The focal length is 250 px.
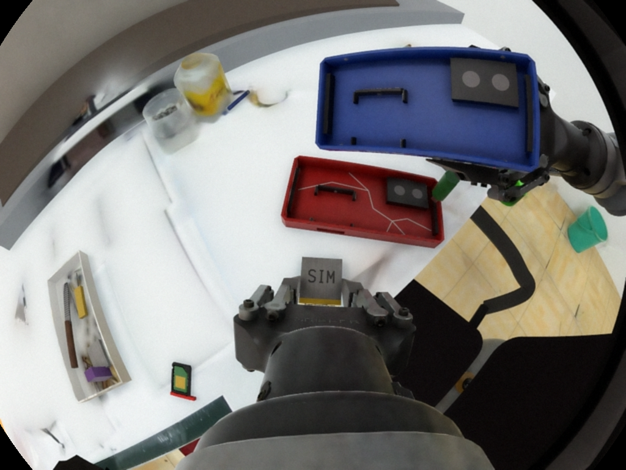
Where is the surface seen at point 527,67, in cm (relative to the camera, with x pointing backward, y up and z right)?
(-10.1, 11.7, 15.0)

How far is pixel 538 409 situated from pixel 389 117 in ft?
1.746

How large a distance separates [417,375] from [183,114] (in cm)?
70.0

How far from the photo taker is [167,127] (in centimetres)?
30.0

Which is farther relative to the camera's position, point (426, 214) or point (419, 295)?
point (419, 295)

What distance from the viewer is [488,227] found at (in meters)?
0.513

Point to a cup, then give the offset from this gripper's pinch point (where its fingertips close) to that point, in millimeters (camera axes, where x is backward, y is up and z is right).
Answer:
(170, 119), offset (-58, 207, -210)

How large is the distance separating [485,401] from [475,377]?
10.2 cm

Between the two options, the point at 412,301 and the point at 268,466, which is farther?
the point at 412,301

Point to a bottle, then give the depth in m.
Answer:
(212, 95), 0.294 m

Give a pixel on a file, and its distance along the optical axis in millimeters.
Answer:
(70, 352), 176 millimeters

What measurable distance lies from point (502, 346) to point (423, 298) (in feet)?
0.880

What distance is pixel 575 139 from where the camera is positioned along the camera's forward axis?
12.0cm

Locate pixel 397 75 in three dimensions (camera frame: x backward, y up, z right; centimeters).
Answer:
(-16.3, 12.5, 6.6)

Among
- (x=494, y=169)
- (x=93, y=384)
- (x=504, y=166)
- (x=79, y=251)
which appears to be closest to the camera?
(x=504, y=166)

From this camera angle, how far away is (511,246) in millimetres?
485

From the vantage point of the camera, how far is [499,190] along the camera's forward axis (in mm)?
157

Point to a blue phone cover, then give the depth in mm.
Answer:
(440,96), 149 mm

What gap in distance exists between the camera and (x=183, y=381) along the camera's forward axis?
19.0 cm

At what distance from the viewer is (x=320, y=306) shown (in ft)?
0.459

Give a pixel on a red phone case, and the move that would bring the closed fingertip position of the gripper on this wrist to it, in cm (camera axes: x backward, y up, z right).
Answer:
(327, 210), offset (-3.2, 6.9, 0.8)

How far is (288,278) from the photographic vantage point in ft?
0.647

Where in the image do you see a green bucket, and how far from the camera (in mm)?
[590, 227], 850 mm
